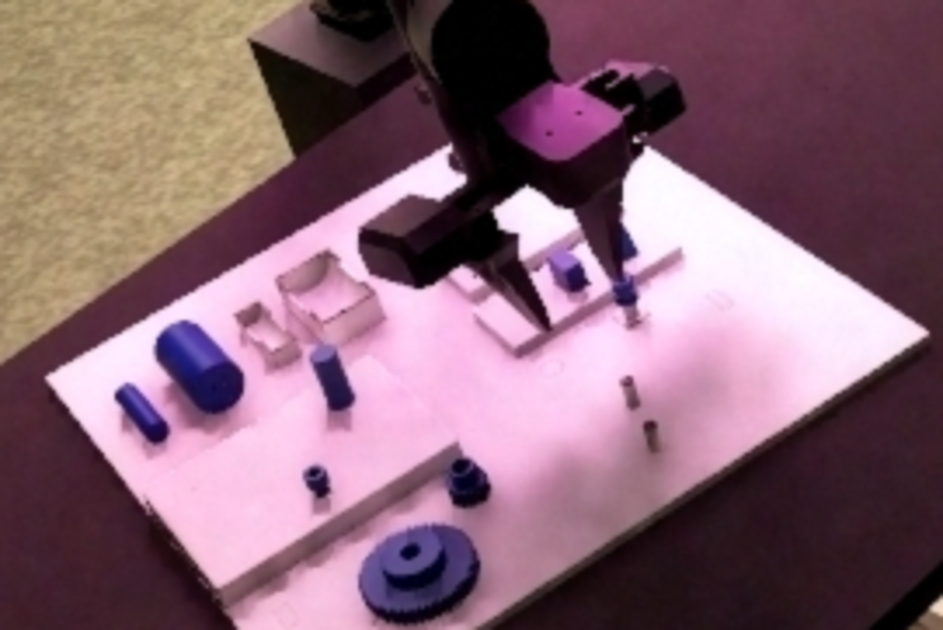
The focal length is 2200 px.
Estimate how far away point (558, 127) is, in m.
1.088
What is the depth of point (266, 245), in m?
1.413
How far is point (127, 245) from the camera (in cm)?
296.7
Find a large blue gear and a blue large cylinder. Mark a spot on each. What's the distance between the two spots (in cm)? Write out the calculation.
Large blue gear: pixel (433, 558), depth ≈ 110.2 cm
Blue large cylinder: pixel (179, 360), depth ≈ 127.6 cm
Offset in the image plane ≈ 17.7 cm
Depth offset = 127.6 - 110.2 = 17.4 cm
Total distance = √(offset in the image plane² + depth offset²) = √(17.7² + 17.4²) = 24.8 cm
